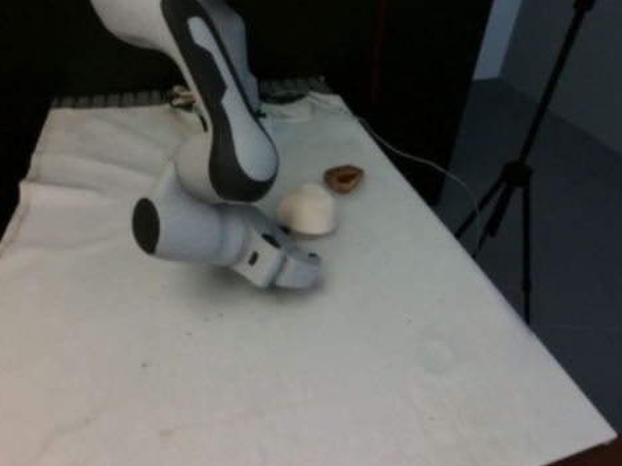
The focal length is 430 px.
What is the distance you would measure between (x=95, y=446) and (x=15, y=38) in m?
1.09

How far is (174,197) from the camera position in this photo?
55.2 centimetres

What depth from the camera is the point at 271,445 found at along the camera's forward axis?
525 mm

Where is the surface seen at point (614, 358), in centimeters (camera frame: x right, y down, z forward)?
(106.1, 43.6, 148.3)

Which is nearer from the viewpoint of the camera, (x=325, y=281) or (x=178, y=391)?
(x=178, y=391)

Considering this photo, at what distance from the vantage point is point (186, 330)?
0.65 metres

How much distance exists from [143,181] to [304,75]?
0.72 m

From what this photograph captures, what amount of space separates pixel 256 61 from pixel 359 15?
35.7cm

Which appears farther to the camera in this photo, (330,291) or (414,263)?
(414,263)

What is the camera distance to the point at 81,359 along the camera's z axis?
606 mm

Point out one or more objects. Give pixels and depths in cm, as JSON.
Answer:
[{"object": "cream bowl", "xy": [308, 213], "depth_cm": 76.8}, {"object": "brown wooden container", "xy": [344, 189], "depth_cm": 88.7}]

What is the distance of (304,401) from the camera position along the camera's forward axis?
56.6 centimetres

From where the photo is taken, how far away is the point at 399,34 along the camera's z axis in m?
1.41

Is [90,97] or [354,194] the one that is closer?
[354,194]

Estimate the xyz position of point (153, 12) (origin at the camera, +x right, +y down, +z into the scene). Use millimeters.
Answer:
(-178, -252, 482)

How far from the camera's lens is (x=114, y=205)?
0.86 meters

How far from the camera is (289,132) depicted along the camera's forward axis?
1086 mm

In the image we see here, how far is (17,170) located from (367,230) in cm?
115.0
